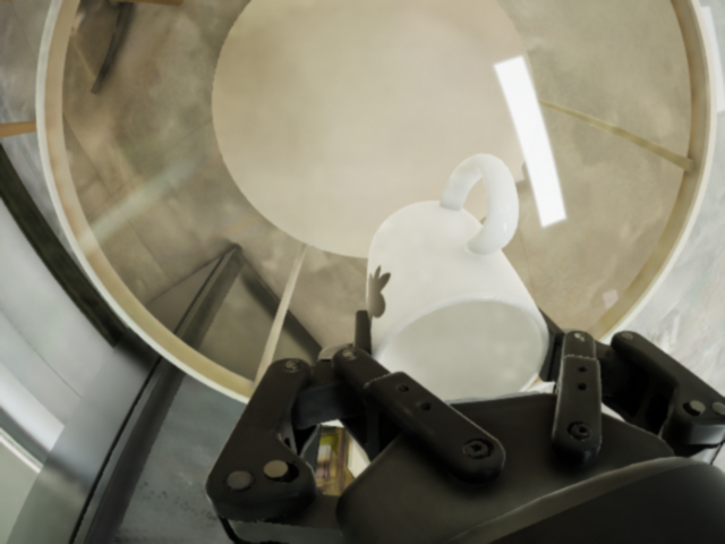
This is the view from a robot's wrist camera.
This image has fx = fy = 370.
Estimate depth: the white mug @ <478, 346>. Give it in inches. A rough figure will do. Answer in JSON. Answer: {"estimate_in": 7}
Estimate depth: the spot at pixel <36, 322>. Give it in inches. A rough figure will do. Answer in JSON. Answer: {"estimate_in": 26}
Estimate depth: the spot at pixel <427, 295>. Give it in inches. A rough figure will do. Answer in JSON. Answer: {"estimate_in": 5}
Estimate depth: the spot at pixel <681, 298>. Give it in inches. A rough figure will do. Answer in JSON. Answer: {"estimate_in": 33}
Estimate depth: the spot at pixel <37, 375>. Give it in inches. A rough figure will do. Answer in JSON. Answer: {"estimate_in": 24}
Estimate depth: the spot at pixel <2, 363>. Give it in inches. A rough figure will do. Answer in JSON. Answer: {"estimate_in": 21}
